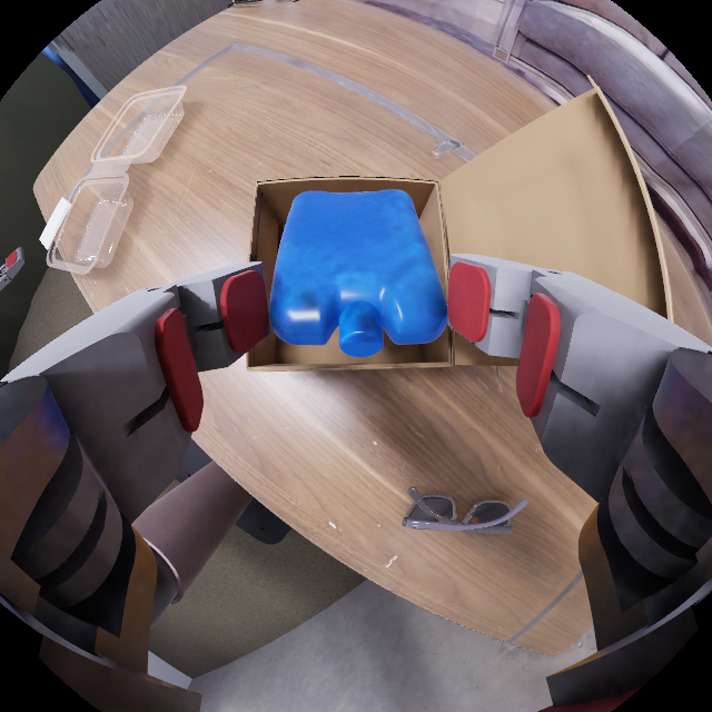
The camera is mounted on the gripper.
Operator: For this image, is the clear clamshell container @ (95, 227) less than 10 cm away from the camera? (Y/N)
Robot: N
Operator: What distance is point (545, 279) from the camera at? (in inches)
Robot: 2.7 in
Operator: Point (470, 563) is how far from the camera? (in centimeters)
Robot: 29.3 cm
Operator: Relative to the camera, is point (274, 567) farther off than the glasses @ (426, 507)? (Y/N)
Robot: Y
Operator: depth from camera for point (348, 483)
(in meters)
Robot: 0.293 m
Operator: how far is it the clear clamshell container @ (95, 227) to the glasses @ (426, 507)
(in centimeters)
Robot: 56.2 cm
